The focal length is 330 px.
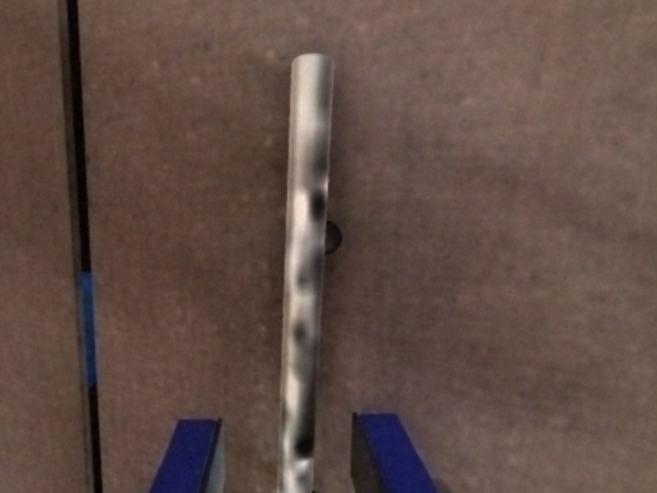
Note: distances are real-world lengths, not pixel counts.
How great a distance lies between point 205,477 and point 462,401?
74 millimetres

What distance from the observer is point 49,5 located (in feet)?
0.371

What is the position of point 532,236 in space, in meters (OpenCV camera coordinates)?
(0.050, -0.003, 0.095)

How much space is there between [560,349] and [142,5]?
6.65 inches

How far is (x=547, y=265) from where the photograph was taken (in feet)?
0.311

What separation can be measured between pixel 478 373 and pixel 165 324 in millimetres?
109

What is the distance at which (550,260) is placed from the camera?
0.095m

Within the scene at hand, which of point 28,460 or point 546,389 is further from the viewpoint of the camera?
point 28,460

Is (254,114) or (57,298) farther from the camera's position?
(57,298)

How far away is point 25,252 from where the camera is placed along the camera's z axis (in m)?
0.133

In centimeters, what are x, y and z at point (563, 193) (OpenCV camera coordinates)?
(5.6, -1.3, 9.2)

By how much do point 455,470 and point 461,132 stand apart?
9.8 cm

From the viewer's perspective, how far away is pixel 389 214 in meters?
0.101

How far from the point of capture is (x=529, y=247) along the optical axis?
0.312 ft

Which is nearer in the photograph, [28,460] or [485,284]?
[485,284]

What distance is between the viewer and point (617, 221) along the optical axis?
91mm

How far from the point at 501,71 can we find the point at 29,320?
0.207 metres

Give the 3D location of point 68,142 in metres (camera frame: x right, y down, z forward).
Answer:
(-0.108, -0.043, 0.121)

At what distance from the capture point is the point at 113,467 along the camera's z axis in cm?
14.1

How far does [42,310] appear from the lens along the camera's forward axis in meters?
0.135

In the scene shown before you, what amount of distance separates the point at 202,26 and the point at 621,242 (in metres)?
0.133
